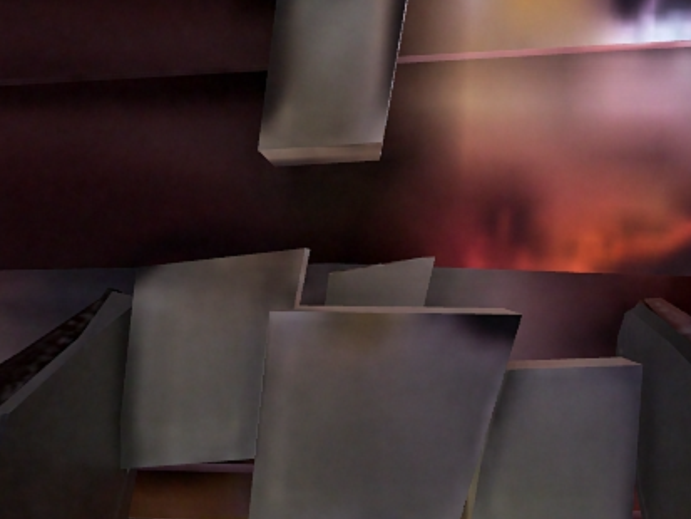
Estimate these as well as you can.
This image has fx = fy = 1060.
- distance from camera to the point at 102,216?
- 6.9 inches
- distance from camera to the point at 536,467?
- 5.3 inches
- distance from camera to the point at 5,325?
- 7.8 inches
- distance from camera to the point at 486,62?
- 6.8 inches
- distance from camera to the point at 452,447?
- 5.0 inches
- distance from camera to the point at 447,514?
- 5.0 inches
